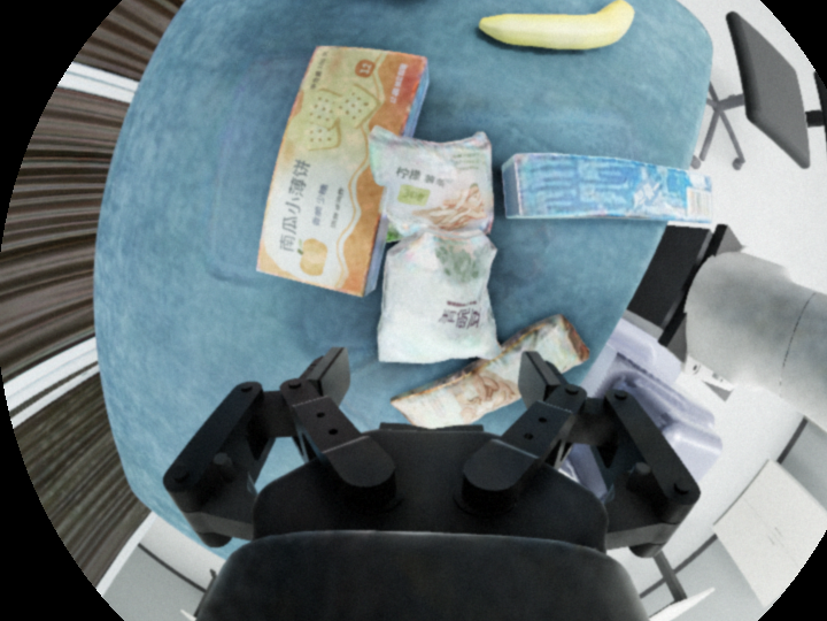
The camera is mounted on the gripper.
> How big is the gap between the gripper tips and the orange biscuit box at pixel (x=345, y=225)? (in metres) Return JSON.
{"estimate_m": 0.127}
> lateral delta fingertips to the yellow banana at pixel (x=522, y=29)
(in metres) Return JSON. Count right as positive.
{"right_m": 0.075}
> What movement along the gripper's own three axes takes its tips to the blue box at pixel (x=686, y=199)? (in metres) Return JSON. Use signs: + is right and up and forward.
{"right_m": 0.224, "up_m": 0.108, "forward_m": 0.078}
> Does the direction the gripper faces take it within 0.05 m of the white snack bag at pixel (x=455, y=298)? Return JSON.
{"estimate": true}
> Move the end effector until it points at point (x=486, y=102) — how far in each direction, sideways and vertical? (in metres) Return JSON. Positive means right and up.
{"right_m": 0.045, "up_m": 0.184}
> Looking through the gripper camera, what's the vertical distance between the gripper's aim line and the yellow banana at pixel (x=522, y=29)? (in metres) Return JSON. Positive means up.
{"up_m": 0.256}
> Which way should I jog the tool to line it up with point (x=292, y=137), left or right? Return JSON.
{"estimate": "left"}
